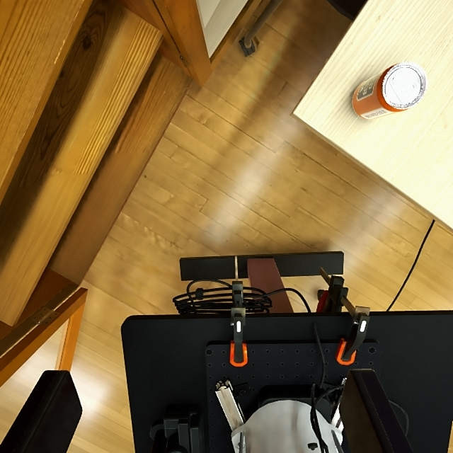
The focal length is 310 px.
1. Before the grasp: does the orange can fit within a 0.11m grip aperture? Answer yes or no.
Yes.
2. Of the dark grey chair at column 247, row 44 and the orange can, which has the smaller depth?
The orange can.
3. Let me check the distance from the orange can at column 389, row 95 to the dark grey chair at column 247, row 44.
About 0.778m.
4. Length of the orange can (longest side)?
About 0.103m.
